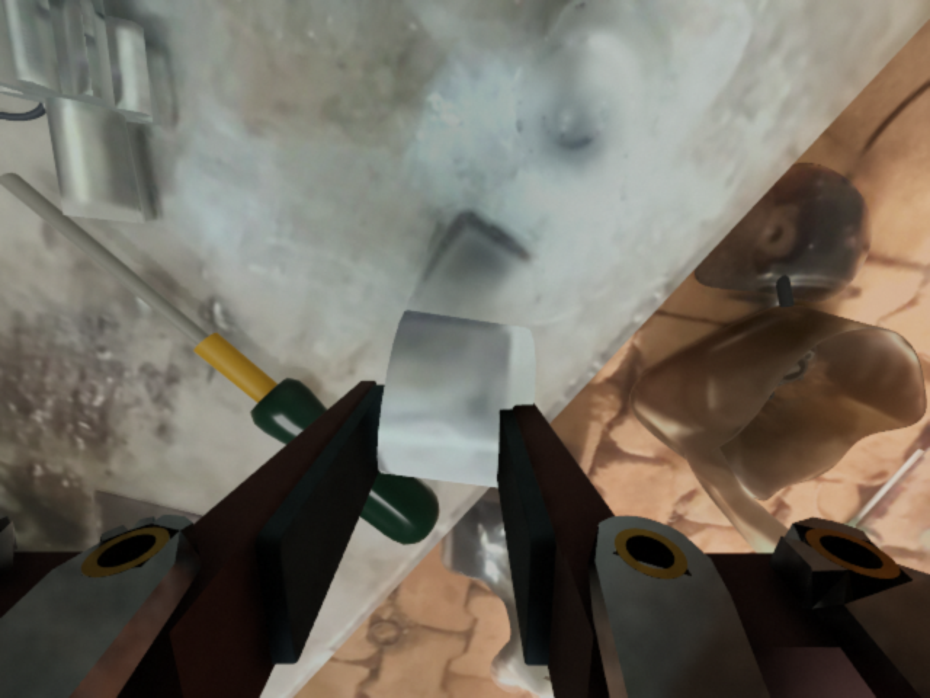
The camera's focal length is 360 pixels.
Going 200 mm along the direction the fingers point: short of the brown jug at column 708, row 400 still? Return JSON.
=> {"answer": true}
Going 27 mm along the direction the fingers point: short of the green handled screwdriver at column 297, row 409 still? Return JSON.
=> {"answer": true}
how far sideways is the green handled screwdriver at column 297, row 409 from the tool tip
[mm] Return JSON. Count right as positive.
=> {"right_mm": -62}
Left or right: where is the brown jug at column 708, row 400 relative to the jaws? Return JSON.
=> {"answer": "right"}
